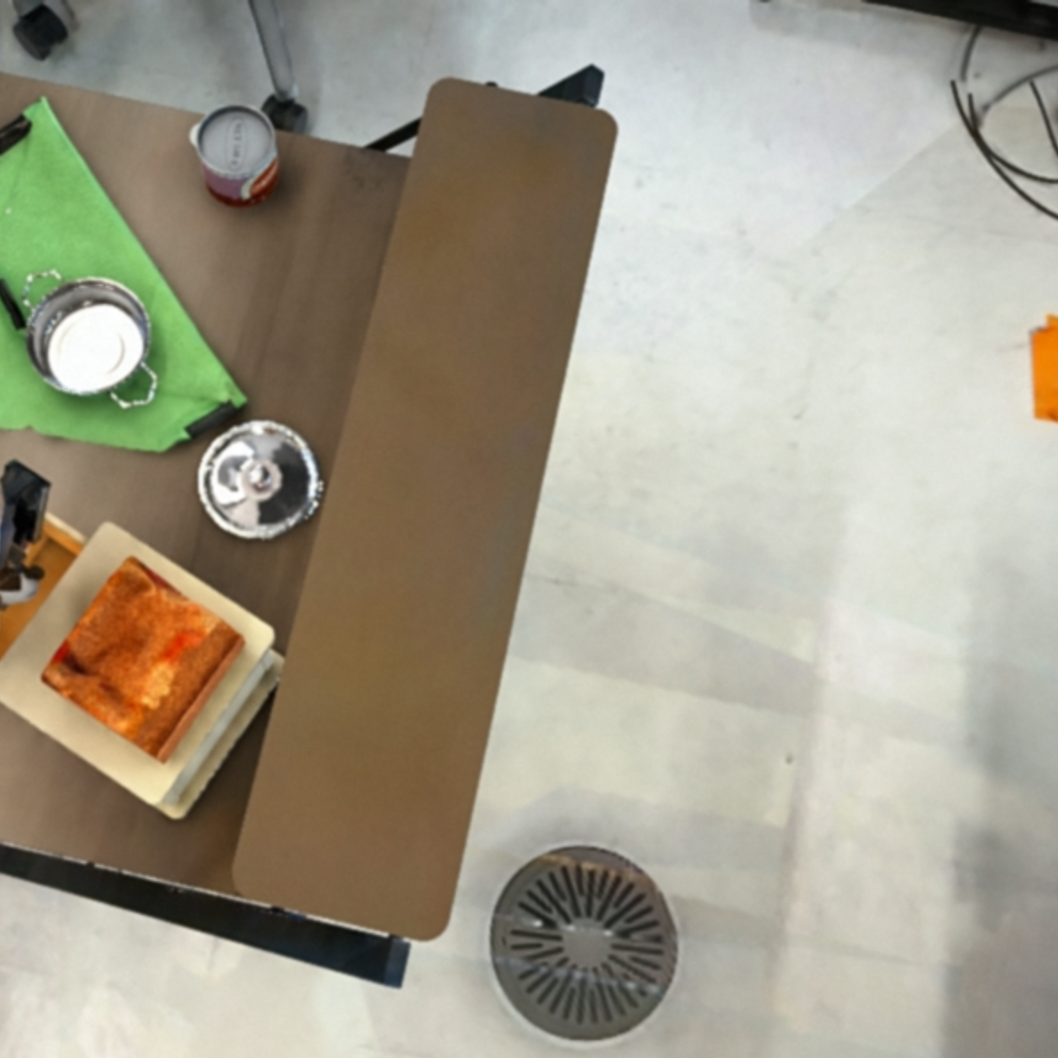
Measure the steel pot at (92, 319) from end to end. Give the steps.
Physical span ≈ 9.9 cm
Opposite edges: (27, 327), (148, 349)
Span in the image = √((148 − 27)² + (349 − 327)²) = 123 px
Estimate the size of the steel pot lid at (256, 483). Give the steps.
Physical span ≈ 9.8 cm
Opposite edges: (217, 523), (302, 437)
Span in the image = √((302 − 217)² + (523 − 437)²) = 121 px
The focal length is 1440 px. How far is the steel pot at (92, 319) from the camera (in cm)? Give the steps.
Depth = focal length × physical span / span in the image = 1440 × 9.9 / 123 = 115.9 cm
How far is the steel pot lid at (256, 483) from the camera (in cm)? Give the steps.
Depth = focal length × physical span / span in the image = 1440 × 9.8 / 121 = 116.6 cm
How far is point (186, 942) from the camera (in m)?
1.75
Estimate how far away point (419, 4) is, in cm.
206.4
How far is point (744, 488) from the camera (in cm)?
188.7
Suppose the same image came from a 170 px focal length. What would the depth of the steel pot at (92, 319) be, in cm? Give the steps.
Depth = focal length × physical span / span in the image = 170 × 9.9 / 123 = 13.7 cm
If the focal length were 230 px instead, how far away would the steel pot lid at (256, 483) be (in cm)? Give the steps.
Depth = focal length × physical span / span in the image = 230 × 9.8 / 121 = 18.6 cm
